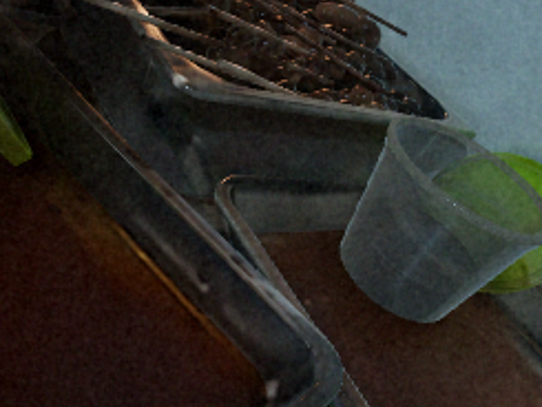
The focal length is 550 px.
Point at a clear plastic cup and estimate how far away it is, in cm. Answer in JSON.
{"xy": [461, 228], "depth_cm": 33.9}
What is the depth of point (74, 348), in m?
0.252
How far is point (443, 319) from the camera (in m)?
0.425
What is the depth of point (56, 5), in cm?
45.9
